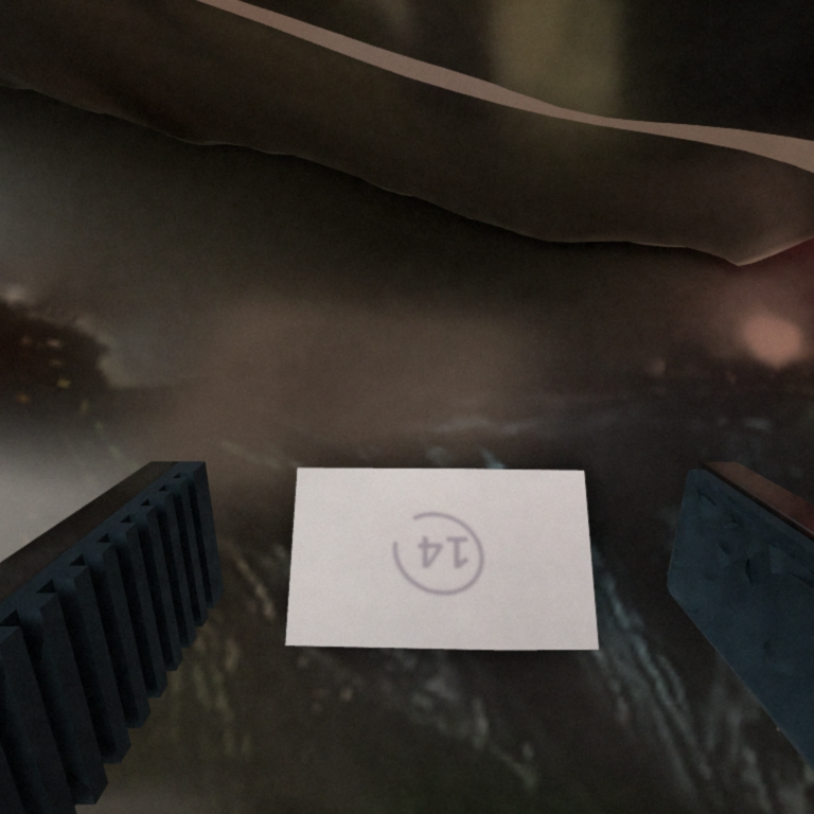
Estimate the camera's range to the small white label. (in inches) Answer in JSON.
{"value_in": 3.5}
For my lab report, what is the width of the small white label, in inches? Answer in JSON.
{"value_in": 1.3}
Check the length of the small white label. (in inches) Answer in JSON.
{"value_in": 2.4}
